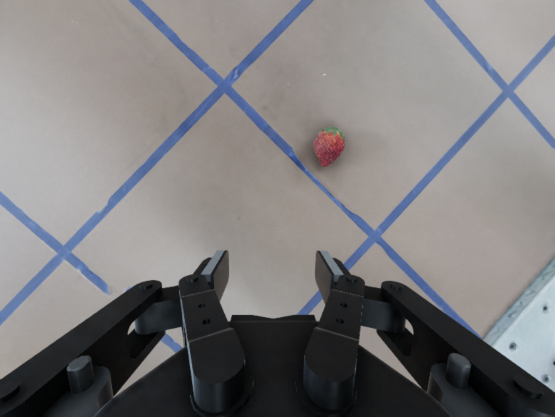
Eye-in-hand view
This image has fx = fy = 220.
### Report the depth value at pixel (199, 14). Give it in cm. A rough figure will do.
24 cm

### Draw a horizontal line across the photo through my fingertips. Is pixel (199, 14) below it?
no

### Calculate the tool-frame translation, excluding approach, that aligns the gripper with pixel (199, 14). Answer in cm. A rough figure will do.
8 cm left and 23 cm up

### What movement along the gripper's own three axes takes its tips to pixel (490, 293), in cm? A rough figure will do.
27 cm right, 9 cm down and 10 cm forward

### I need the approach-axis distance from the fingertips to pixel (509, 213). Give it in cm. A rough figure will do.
12 cm

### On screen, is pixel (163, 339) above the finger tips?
no

